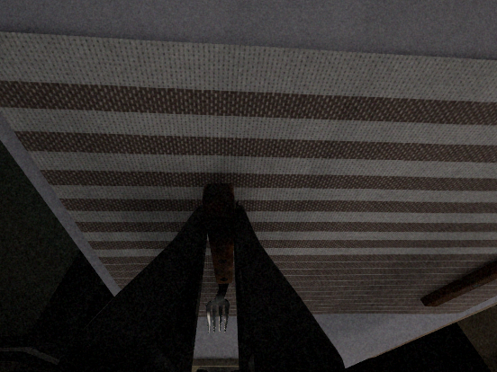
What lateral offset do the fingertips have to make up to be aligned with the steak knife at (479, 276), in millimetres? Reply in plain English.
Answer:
The side-to-side move that centers the gripper on the steak knife at (479, 276) is 254 mm to the right.
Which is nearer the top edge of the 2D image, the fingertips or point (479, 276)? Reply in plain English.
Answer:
The fingertips are nearer the top of the 2D image than point (479, 276).
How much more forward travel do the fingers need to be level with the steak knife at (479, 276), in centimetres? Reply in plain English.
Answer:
Measured along the approach axis, the fingertips are short of the steak knife at (479, 276) by 1.7 cm.
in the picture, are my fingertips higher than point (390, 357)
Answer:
Yes.
